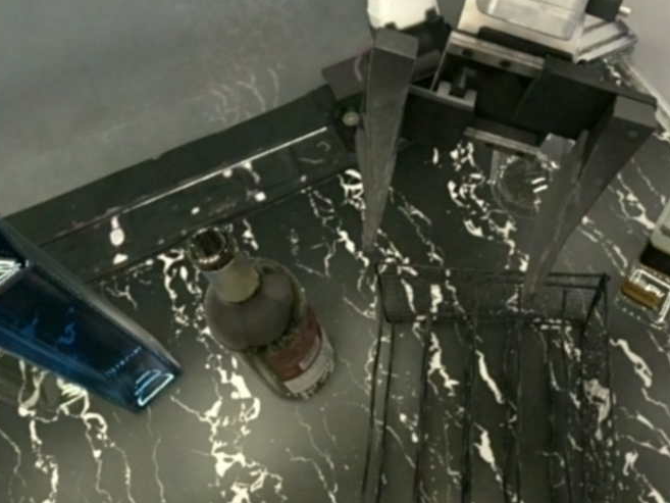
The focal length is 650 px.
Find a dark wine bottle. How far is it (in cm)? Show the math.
Pixel: (252, 320)
Edges: (221, 345), (292, 275)
Span in pixels = √((292 - 221)² + (345 - 275)²) = 100 px
Real span ≈ 7.2 cm
Distance = focal length · real span / span in pixels = 650 · 7.2 / 100 = 46.8 cm
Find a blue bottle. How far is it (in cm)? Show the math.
Pixel: (85, 335)
Edges: (18, 358), (79, 279)
Span in pixels = √((79 - 18)² + (358 - 279)²) = 100 px
Real span ≈ 7.3 cm
Distance = focal length · real span / span in pixels = 650 · 7.3 / 100 = 47.5 cm
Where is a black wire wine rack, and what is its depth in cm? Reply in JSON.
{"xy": [395, 277], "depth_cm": 56.4}
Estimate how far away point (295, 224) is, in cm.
73.7
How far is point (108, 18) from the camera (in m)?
0.903
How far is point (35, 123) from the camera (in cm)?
81.6
